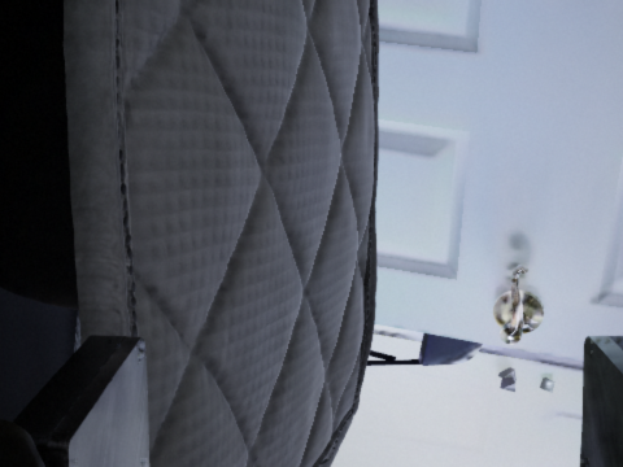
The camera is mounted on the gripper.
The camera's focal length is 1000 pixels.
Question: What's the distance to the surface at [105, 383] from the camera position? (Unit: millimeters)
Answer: 114 mm

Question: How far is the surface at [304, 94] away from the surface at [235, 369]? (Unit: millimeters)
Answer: 79 mm

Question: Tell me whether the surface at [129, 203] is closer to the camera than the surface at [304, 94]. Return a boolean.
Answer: true

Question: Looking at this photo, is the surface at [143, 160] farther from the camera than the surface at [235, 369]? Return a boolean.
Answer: false

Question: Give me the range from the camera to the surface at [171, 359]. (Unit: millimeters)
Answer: 208 mm

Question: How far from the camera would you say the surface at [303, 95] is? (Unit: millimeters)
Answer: 271 mm

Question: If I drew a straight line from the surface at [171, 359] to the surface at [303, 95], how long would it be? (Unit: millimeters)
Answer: 94 mm

